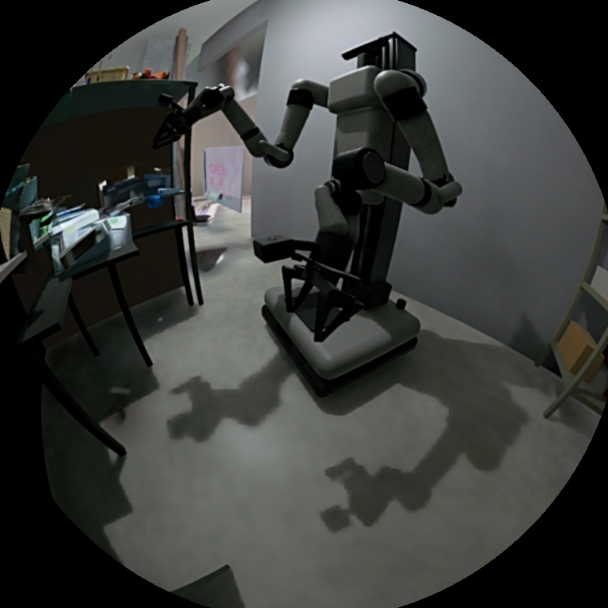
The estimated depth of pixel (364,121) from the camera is 41.5 cm.
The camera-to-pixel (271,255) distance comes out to 24.4 cm.
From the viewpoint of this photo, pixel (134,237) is 62.6 cm away.
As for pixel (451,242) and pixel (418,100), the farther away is pixel (451,242).
